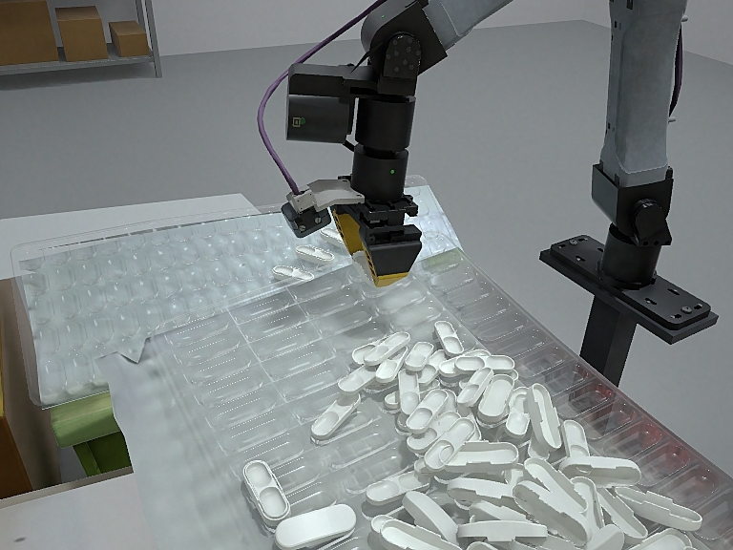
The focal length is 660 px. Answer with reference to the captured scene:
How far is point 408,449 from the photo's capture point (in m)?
0.590

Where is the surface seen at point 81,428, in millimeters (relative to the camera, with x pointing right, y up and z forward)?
(-353, -190, 816)

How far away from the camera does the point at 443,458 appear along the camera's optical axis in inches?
22.70

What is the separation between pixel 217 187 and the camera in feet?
7.999

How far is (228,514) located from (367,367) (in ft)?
0.659

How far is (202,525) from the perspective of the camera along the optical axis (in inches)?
21.84

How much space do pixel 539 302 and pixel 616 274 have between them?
108.1 cm

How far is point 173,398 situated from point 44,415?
0.753 m

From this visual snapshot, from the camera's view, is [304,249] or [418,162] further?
[418,162]

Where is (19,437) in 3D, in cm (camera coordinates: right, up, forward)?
(-47.4, -22.2, 90.1)

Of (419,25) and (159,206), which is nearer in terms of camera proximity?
(419,25)

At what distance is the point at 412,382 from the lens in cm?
66.5

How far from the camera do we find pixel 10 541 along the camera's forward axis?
60.4 centimetres

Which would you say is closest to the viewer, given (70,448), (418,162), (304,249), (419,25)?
(419,25)

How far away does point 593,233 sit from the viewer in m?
2.196

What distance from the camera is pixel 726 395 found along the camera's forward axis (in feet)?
5.050

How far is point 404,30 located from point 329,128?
0.114m

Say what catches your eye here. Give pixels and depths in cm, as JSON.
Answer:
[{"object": "white insert", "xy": [405, 394], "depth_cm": 64.6}, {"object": "white shell", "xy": [548, 510], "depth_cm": 52.7}]
